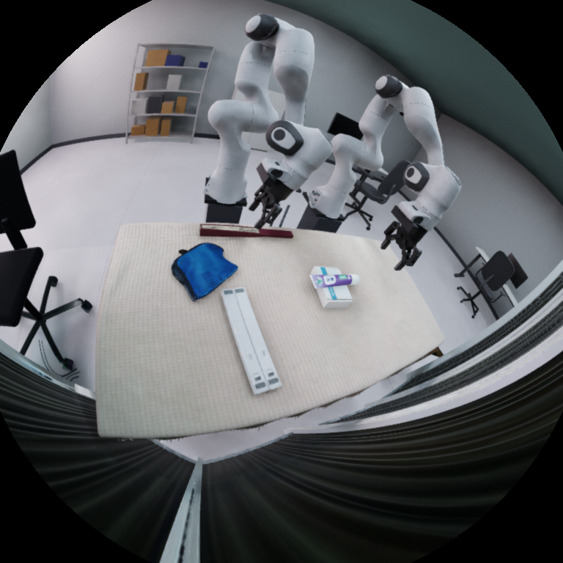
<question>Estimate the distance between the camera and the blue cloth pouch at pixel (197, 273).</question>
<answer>roughly 517 mm</answer>
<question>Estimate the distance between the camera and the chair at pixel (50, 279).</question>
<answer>roughly 820 mm</answer>
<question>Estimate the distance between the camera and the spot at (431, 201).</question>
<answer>roughly 428 mm</answer>
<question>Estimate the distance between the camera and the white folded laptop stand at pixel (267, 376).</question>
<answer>roughly 418 mm</answer>
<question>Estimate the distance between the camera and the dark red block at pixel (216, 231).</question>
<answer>roughly 634 mm</answer>
